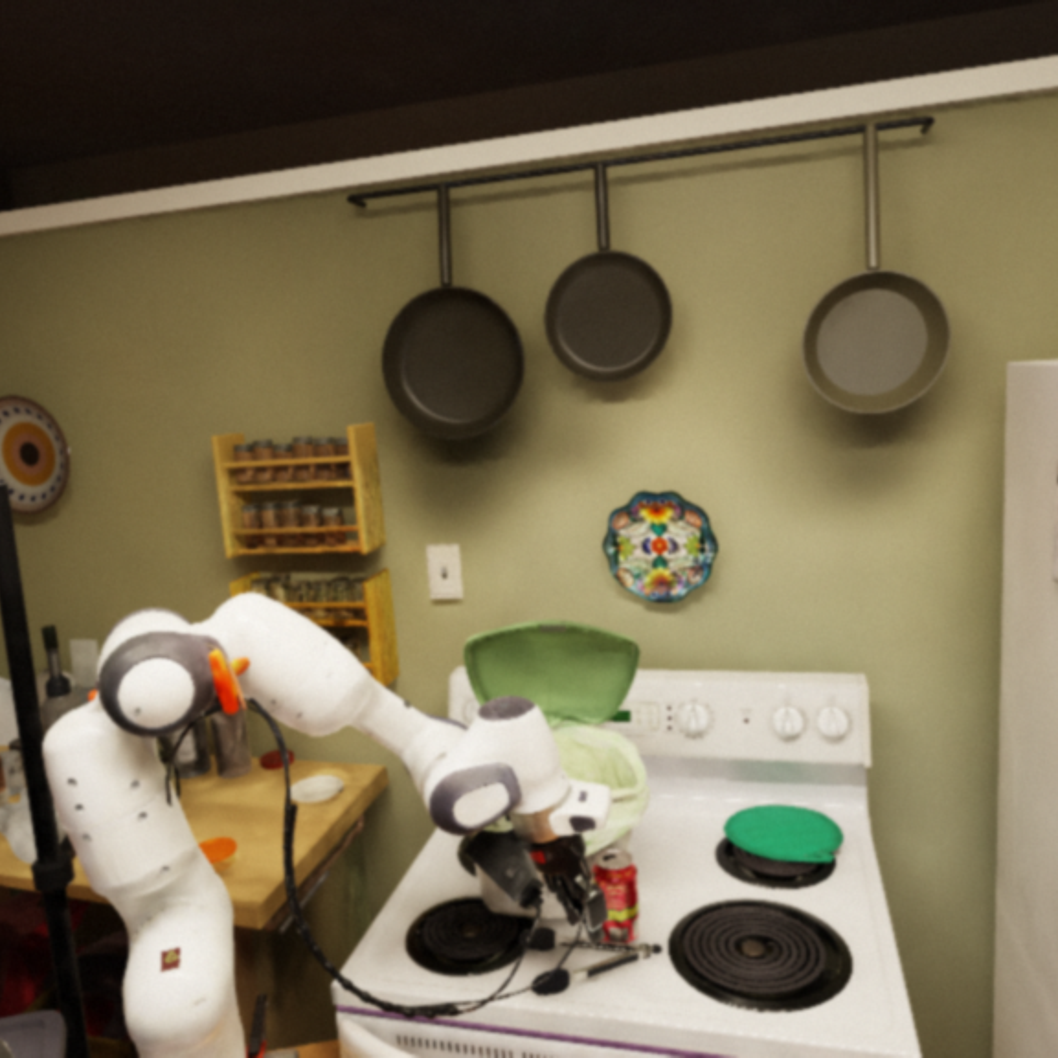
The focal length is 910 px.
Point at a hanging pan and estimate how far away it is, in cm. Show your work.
Location: (456, 335)
Edge pixels: (411, 299), (521, 338)
Apparent span = √((521 − 411)² + (338 − 299)²) = 117 px
Real span ≈ 21.9 cm
Depth = focal length × real span ÷ apparent span = 910 × 21.9 ÷ 117 = 170.3 cm
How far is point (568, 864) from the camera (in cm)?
115.1
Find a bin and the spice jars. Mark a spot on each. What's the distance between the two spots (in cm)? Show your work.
Bin: at (537, 667), depth ≈ 147.7 cm
Spice jars: at (291, 509), depth ≈ 187.2 cm
Difference in the image plane ≈ 55.8 cm
Depth difference = 187.2 − 147.7 = 39.5 cm
Straight-line distance = √(difference in the image plane² + depth difference²) = √(55.8² + 39.5²) = 68.4 cm
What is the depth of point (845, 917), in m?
1.332
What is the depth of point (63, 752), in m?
0.914
